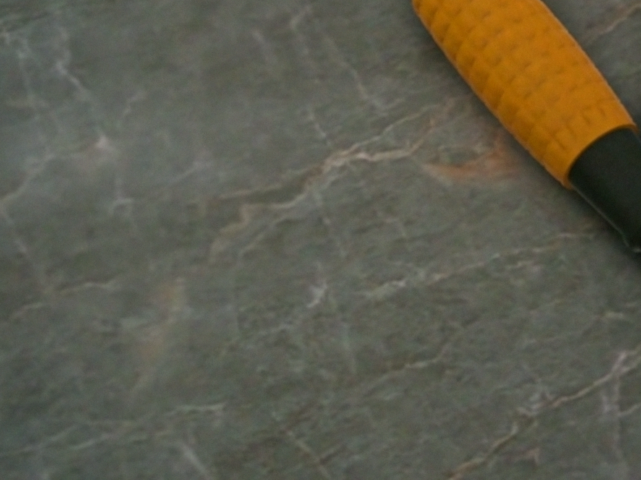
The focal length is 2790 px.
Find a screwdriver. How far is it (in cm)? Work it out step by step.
Location: (501, 40)
Edge pixels: (554, 177), (629, 115)
Size in the image = sqrt((629 - 554)**2 + (177 - 115)**2) = 97 px
True size ~ 1.9 cm
Depth = focal length * true size / size in the image = 2790 * 1.9 / 97 = 54.6 cm
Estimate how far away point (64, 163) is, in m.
0.582
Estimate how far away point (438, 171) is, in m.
0.575
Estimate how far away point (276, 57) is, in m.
0.593
